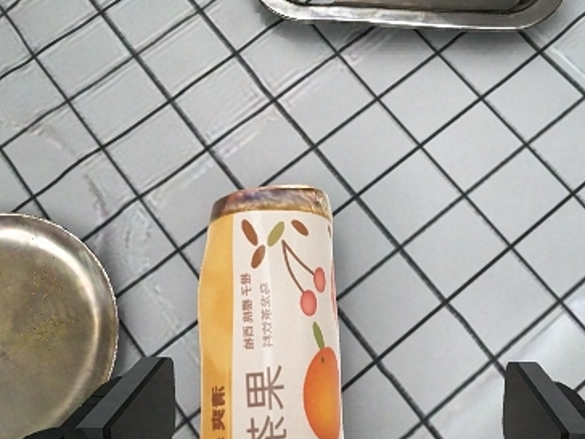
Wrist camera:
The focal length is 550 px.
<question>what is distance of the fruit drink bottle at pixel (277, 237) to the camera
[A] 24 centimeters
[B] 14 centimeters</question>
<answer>[A] 24 centimeters</answer>
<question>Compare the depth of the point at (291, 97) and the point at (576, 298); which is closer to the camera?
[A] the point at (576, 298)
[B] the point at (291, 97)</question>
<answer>[A] the point at (576, 298)</answer>
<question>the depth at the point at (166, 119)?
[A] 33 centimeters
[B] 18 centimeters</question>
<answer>[A] 33 centimeters</answer>
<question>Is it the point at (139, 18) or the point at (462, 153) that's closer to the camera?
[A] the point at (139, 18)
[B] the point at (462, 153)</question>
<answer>[B] the point at (462, 153)</answer>
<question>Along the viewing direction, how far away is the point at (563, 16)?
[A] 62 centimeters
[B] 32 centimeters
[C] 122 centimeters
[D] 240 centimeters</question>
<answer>[B] 32 centimeters</answer>
